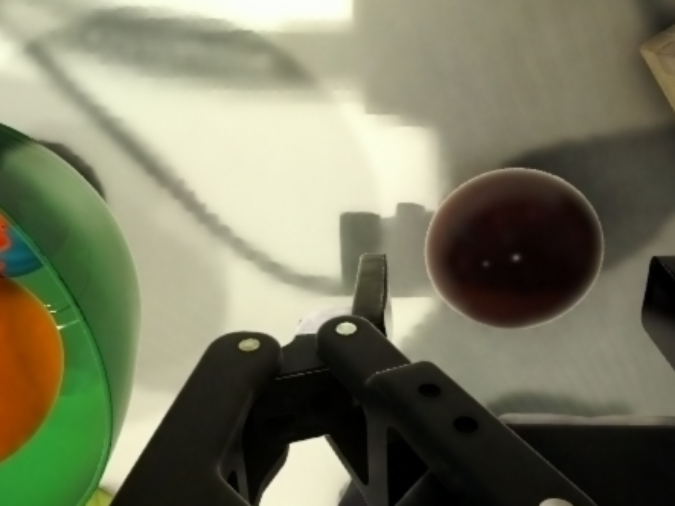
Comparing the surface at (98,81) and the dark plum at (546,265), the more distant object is the surface at (98,81).
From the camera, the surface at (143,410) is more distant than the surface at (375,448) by one hundred seventy-three millimetres.
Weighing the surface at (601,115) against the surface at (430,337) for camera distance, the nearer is the surface at (601,115).
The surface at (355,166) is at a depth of two hundred seventeen millimetres.
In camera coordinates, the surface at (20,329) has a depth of two hundred five millimetres.
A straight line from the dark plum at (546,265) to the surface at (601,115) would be sixty-seven millimetres long.
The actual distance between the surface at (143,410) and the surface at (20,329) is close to eighty-five millimetres.
